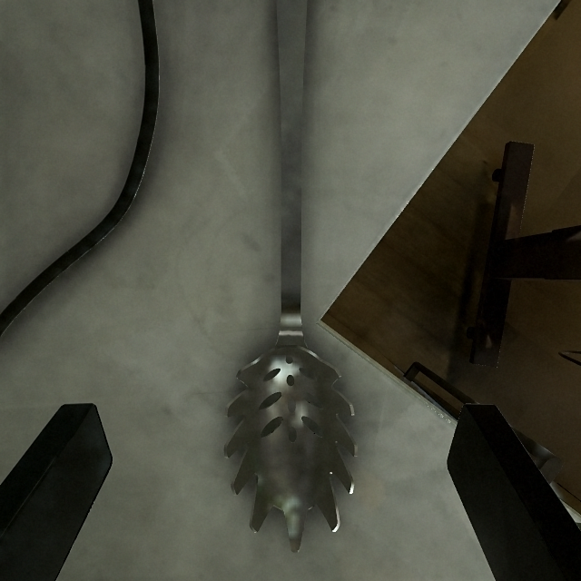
The power cord at (145, 9) appears at a camera distance of 169 mm.
Measured from the camera, point (543, 36) is 1080 mm away.
The z-distance from the camera to the steel pasta server at (280, 477) is 194 mm.
The picture puts point (413, 371) at a depth of 609 mm.
Out of point (397, 241) and point (20, 477), closest to the camera is point (20, 477).
A string stretched from the steel pasta server at (280, 477) to point (20, 477) would measure 149 mm.
The distance between the lens and point (525, 349) is 1118 mm.
